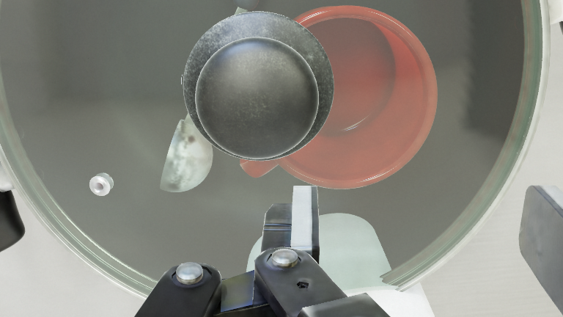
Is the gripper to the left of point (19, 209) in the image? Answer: No
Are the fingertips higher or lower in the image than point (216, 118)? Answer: Lower
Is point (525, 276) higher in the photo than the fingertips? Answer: No
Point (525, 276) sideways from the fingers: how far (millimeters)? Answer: 126 right
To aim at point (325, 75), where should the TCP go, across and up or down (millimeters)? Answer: 23 left, 18 up
